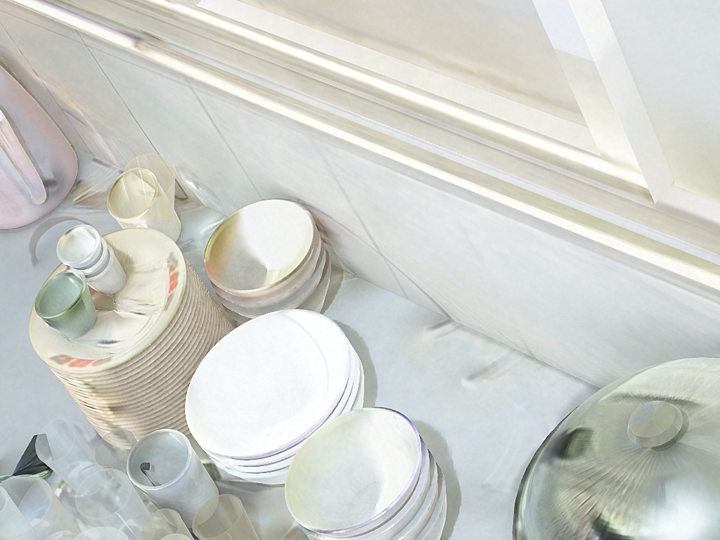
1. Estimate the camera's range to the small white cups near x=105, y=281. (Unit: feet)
8
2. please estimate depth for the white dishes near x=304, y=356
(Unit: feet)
8
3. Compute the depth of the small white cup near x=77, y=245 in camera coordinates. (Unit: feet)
8
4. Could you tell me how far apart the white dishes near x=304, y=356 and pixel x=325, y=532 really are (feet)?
1
